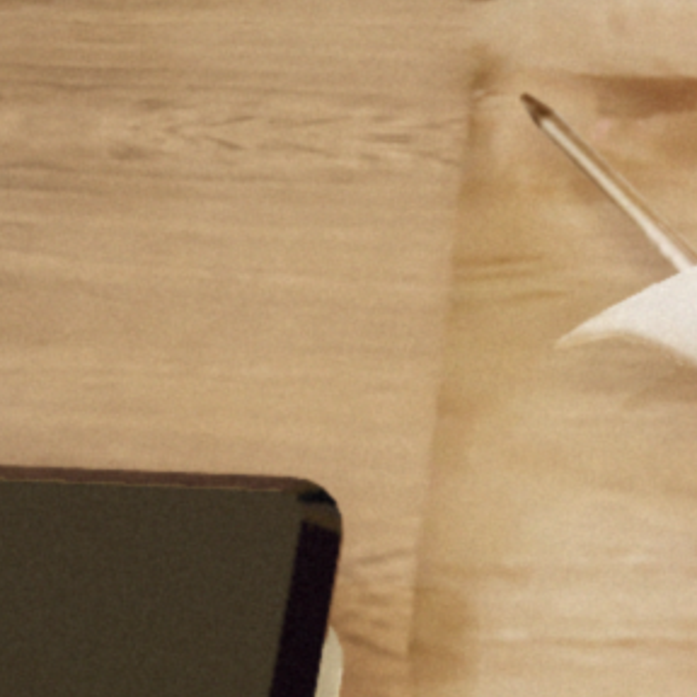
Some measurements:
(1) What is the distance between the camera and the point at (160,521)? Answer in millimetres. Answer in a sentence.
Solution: Seen from the camera, the point at (160,521) lies at a depth of 162 millimetres.
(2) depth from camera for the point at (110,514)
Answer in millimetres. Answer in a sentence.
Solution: The distance between the lens and the point at (110,514) is 164 millimetres.
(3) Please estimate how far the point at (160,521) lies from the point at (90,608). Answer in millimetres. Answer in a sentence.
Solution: The vector from the point at (160,521) to the point at (90,608) has a length of 15 millimetres.
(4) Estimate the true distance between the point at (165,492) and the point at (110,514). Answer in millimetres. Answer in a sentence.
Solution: The point at (165,492) and the point at (110,514) sit about 8 millimetres from each other.
